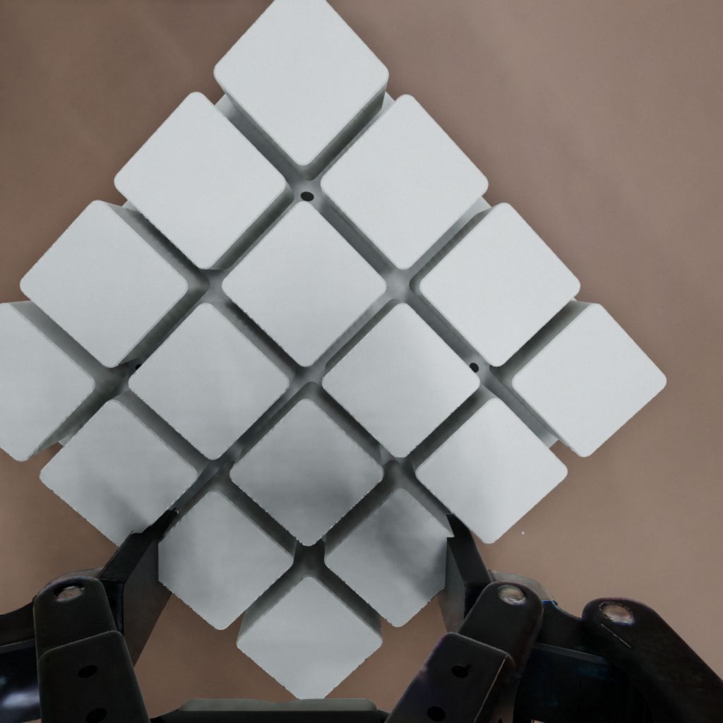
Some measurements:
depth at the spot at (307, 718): 3.1 inches
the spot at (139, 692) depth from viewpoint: 2.9 inches
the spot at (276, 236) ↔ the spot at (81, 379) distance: 2.2 inches
